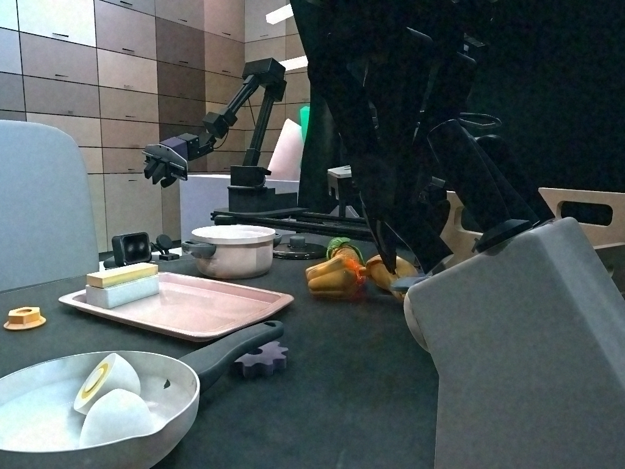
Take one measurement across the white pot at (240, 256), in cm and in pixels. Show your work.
Actual size ≈ 11.9 cm
Edge pixels: (183, 251), (272, 251)
Size in the image = 272 − 183 = 89 px
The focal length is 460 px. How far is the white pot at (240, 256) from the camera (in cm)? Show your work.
Distance from the camera = focal length × actual size ÷ size in the image = 460 × 11.9 ÷ 89 = 61.5 cm
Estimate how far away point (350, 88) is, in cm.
20.4
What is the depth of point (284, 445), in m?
0.264
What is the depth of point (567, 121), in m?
0.878
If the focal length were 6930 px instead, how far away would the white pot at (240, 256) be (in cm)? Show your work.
Distance from the camera = focal length × actual size ÷ size in the image = 6930 × 11.9 ÷ 89 = 926.6 cm
